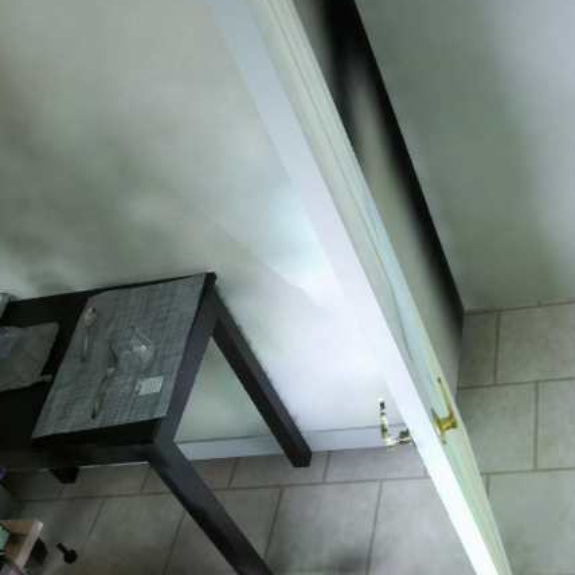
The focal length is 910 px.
Operator: Tell me the width of the clear stemless glass in the real world. Give it in cm.
Robot: roughly 12 cm
